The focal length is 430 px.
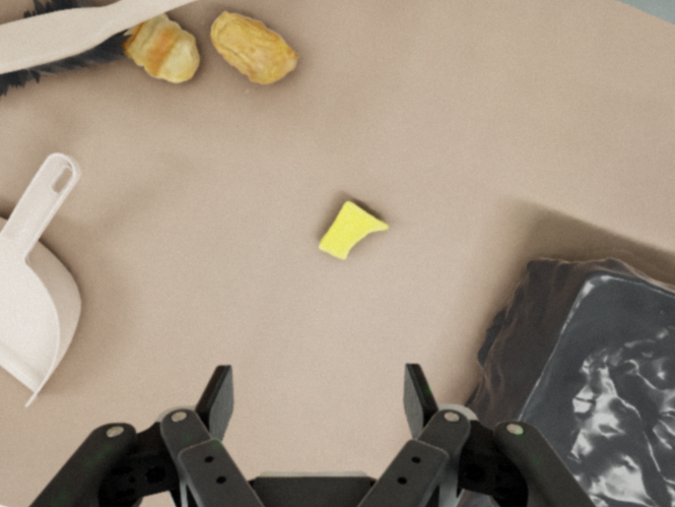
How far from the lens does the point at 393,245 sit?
49.1cm

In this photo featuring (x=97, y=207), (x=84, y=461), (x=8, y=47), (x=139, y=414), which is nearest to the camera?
(x=84, y=461)

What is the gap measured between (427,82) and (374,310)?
0.835 ft

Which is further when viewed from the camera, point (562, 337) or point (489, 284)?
point (489, 284)

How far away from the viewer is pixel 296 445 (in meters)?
0.541

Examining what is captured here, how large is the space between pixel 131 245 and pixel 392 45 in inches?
13.99

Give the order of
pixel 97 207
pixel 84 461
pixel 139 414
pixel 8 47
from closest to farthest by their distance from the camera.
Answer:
pixel 84 461
pixel 8 47
pixel 97 207
pixel 139 414

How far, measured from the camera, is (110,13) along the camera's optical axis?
0.382 m

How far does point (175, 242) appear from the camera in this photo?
0.485 metres

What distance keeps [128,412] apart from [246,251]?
0.253 m

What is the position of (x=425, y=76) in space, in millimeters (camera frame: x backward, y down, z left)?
(-452, -183, -91)

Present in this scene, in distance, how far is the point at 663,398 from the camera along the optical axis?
45.2 cm

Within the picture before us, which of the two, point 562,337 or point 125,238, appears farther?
point 125,238

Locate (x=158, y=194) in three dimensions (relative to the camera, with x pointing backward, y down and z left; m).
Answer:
(-0.474, -0.065, 0.197)

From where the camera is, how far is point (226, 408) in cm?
17.5

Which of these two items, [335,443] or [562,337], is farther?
[335,443]

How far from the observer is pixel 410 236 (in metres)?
0.490

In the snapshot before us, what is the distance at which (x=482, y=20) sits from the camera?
1.445 ft

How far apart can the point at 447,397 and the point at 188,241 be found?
0.360m

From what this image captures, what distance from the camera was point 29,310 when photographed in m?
0.495

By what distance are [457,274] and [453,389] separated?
144 mm

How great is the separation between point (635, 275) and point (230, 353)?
16.70 inches

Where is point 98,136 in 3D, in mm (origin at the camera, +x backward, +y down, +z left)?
(-460, -125, 256)
